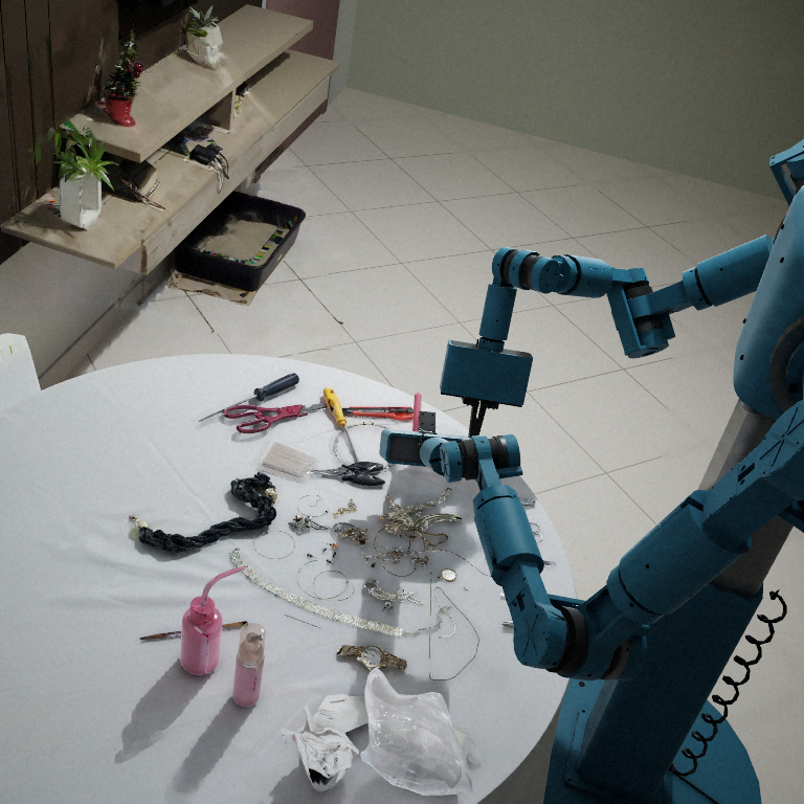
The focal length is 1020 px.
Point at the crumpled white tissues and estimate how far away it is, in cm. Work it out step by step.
Pixel: (322, 753)
Edge pixels: (298, 730), (343, 775)
Apparent span = √((343 − 298)² + (775 − 730)²) = 64 px
Real span ≈ 7.9 cm
Depth = focal length × real span ÷ apparent span = 1020 × 7.9 ÷ 64 = 125.9 cm
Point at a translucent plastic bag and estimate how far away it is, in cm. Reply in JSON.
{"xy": [427, 737], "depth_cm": 125.5}
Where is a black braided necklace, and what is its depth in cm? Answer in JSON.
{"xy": [166, 543], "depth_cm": 149.1}
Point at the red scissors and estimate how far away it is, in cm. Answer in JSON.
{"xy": [304, 409], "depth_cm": 180.6}
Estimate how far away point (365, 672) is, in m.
1.39
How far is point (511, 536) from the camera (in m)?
1.27
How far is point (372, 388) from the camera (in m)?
1.90
